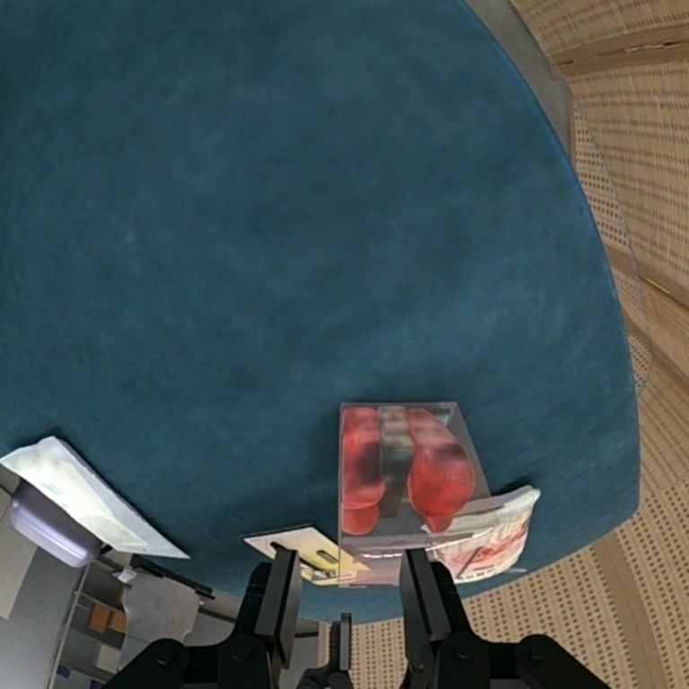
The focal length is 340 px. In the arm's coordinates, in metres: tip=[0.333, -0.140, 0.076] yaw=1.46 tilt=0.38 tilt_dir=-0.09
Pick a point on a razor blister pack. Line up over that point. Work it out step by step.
Razor blister pack: pixel (309, 546)
Going straight down, the gripper lands at: (345, 355)
Gap right in the image ≈ -0.041 m
Gap up in the image ≈ -0.263 m
Image right, in the arm's axes = (cos(yaw), sin(yaw)) = (cos(1.46), sin(1.46)) = (0.111, 0.994)
Image up, in the arm's axes = (-sin(yaw), cos(yaw)) = (-0.994, 0.111)
Move = gap right × image right + gap up × image up = -0.041 × (0.111, 0.994) + (-0.263) × (-0.994, 0.111) = (0.257, -0.070) m
Target = tip + move = (0.333, -0.140) + (0.257, -0.070) = (0.590, -0.210) m
Length of the move = √(0.257² + (-0.070)²) = 0.266 m
Lined up before the move (within 0.02 m)? 0.266 ≥ 0.02, so no
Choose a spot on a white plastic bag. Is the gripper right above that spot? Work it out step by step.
White plastic bag: pixel (37, 465)
Going straight down, the gripper lands at: (345, 355)
Gap right in the image ≈ -0.354 m
Gap up in the image ≈ -0.138 m
Image right, in the arm's axes = (cos(yaw), sin(yaw)) = (cos(1.46), sin(1.46)) = (0.111, 0.994)
Image up, in the arm's axes = (-sin(yaw), cos(yaw)) = (-0.994, 0.111)
Move = gap right × image right + gap up × image up = -0.354 × (0.111, 0.994) + (-0.138) × (-0.994, 0.111) = (0.098, -0.367) m
Target = tip + move = (0.333, -0.140) + (0.098, -0.367) = (0.431, -0.507) m
Length of the move = √(0.098² + (-0.367)²) = 0.380 m
Lined up (within 0.02 m)? 0.380 ≥ 0.02, so no
